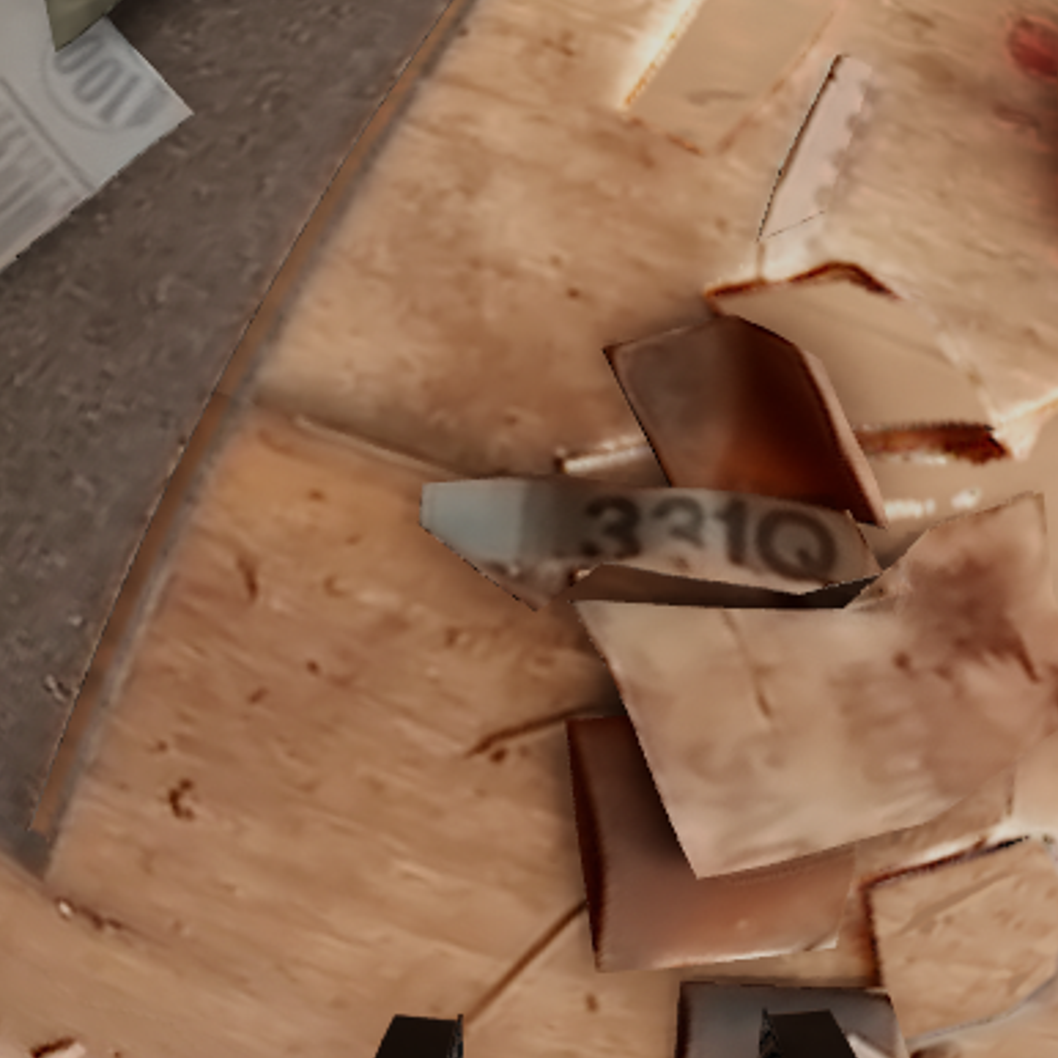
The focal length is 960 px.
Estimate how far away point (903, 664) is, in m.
0.150
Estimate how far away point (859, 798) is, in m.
0.143
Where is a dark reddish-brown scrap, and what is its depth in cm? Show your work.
Position in the image: (694, 398)
Opposite edges: (663, 474), (835, 396)
Size in pixels = sqrt((835 - 663)**2 + (474 - 396)**2) = 189 px
Actual size ~ 3.0 cm
Depth = focal length * actual size / size in pixels = 960 * 3.0 / 189 = 15.2 cm
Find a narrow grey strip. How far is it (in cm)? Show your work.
Position in the image: (697, 541)
Opposite edges: (448, 548), (854, 522)
Size in pixels = sqrt((854 - 448)**2 + (548 - 522)**2) = 407 px
Actual size ~ 6.5 cm
Depth = focal length * actual size / size in pixels = 960 * 6.5 / 407 = 15.3 cm
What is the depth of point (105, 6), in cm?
15.0
